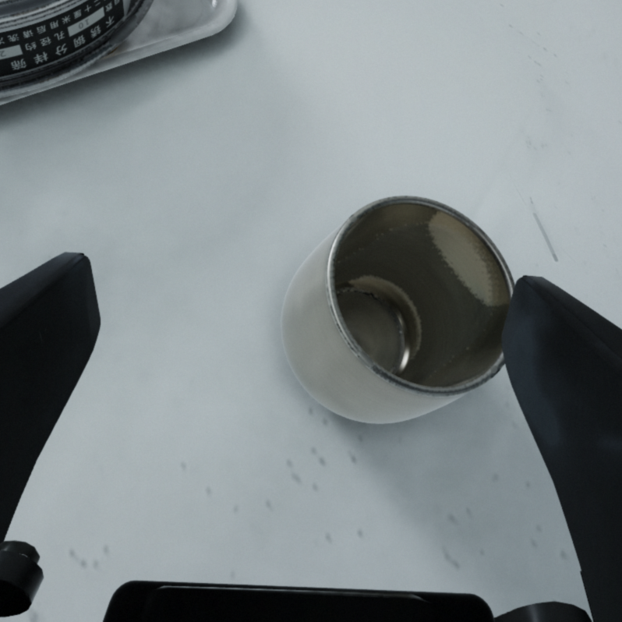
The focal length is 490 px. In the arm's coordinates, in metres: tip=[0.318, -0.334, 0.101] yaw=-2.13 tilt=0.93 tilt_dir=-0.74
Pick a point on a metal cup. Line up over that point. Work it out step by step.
Metal cup: pixel (429, 294)
Going straight down, the gripper lands at: (248, 377)
Error right in the image ≈ 0.072 m
Error up in the image ≈ 0.037 m
Image right, in the arm's axes = (cos(yaw), sin(yaw)) = (cos(-2.13), sin(-2.13)) = (-0.531, -0.848)
Image up, in the arm's axes = (-sin(yaw), cos(yaw)) = (0.848, -0.531)
Move = error right * image right + error up * image up = 0.072 * (-0.531, -0.848) + 0.037 * (0.848, -0.531) = (-0.007, -0.081) m
New position = tip + move = (0.318, -0.334) + (-0.007, -0.081) = (0.311, -0.415) m
Length of the move = sqrt((-0.007)^2 + (-0.081)^2) = 0.081 m
Lined up before moving (within 0.02 m)? 0.081 >= 0.02, so no
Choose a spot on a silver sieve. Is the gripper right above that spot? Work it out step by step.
Silver sieve: pixel (35, 28)
Going straight down, the gripper lands at: (248, 377)
Error right in the image ≈ -0.104 m
Error up in the image ≈ 0.125 m
Image right, in the arm's axes = (cos(yaw), sin(yaw)) = (cos(-2.13), sin(-2.13)) = (-0.531, -0.848)
Image up, in the arm's axes = (-sin(yaw), cos(yaw)) = (0.848, -0.531)
Move = error right * image right + error up * image up = -0.104 * (-0.531, -0.848) + 0.125 * (0.848, -0.531) = (0.161, 0.022) m
New position = tip + move = (0.318, -0.334) + (0.161, 0.022) = (0.479, -0.312) m
Length of the move = sqrt(0.161^2 + 0.022^2) = 0.162 m
Lined up (within 0.02 m)? 0.162 >= 0.02, so no
